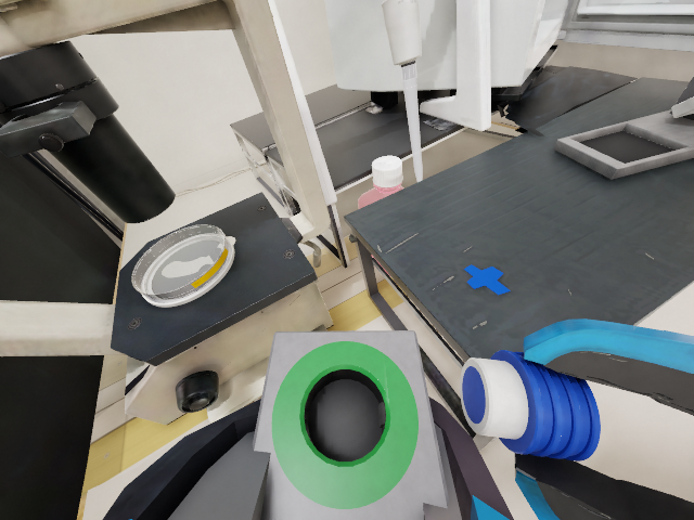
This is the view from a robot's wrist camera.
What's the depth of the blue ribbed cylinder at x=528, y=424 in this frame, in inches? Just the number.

4.1

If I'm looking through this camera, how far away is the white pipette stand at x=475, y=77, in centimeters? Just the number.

37.1

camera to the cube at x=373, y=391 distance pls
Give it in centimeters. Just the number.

12.1

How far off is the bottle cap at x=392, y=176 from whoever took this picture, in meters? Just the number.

0.338

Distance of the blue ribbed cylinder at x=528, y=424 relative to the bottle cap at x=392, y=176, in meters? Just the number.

0.292

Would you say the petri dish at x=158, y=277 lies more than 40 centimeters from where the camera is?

No

